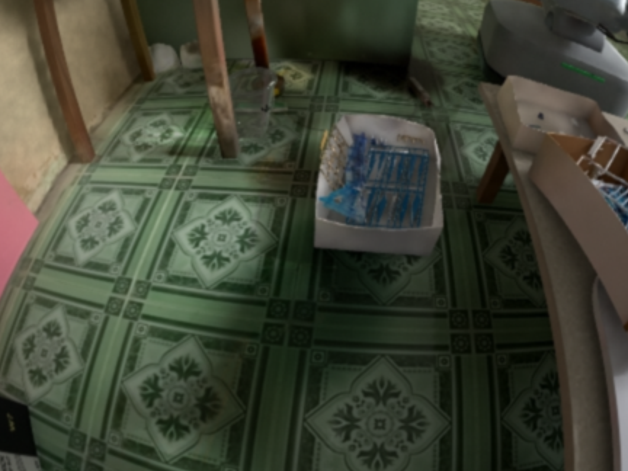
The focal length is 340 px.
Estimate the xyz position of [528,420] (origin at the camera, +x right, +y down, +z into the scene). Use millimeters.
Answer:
(356, 321, 444)

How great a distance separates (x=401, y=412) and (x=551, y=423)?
0.28 m

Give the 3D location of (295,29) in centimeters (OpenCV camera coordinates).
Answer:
(-6.8, -68.9, 101.1)

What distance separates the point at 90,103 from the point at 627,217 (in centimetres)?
133.8

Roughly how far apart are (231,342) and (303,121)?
1.967 ft

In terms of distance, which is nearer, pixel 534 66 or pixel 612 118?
pixel 612 118

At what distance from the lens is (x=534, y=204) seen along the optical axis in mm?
394

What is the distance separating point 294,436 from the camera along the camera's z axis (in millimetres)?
464

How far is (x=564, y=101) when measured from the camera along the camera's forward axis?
50.9cm

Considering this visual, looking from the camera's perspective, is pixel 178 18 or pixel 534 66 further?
pixel 178 18

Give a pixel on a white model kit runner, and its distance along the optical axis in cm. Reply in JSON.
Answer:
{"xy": [593, 149], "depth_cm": 36.8}

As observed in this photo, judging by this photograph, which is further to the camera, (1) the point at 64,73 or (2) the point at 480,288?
(1) the point at 64,73

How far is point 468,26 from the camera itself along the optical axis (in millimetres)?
1365

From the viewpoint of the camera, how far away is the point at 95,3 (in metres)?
0.77

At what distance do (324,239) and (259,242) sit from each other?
0.13m

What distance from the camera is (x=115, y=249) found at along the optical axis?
2.178ft

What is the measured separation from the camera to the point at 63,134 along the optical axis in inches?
31.52

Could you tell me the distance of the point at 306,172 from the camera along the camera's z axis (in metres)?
0.78

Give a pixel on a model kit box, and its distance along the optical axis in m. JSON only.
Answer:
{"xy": [5, 417], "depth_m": 0.373}
